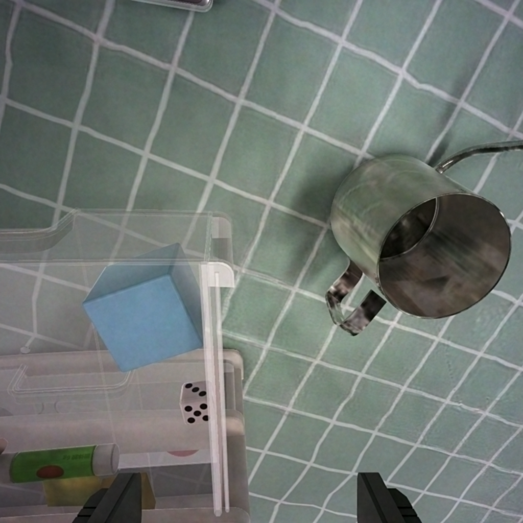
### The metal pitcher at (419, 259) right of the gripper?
Yes

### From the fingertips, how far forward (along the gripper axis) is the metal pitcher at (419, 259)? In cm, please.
11.4 cm

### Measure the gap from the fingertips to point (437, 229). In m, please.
0.193 m

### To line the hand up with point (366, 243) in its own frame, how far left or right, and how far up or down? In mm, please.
Right by 55 mm; up by 91 mm

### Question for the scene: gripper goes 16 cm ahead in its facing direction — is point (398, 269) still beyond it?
No

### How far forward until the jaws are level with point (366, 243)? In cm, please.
5.4 cm

